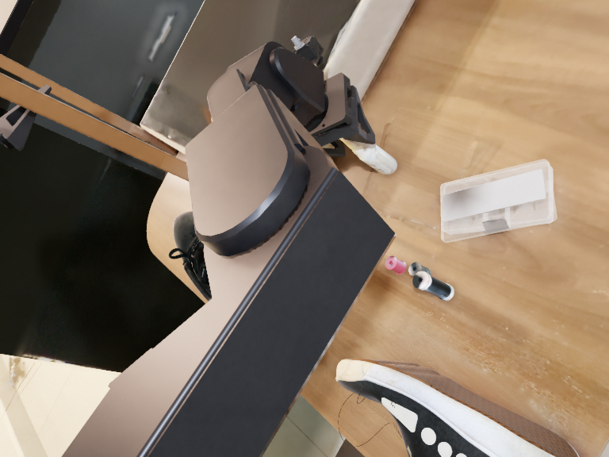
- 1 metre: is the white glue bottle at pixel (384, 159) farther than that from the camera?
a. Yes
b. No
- b. No
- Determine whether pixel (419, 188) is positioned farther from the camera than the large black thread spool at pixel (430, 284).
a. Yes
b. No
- a. Yes
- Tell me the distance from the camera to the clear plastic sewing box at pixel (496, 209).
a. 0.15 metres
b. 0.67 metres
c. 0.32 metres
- b. 0.67 metres
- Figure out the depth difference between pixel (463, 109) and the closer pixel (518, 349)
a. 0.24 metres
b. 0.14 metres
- b. 0.14 metres
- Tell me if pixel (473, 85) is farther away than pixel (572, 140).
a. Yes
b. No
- a. Yes
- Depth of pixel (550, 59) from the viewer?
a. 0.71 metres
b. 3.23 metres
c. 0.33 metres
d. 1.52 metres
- a. 0.71 metres
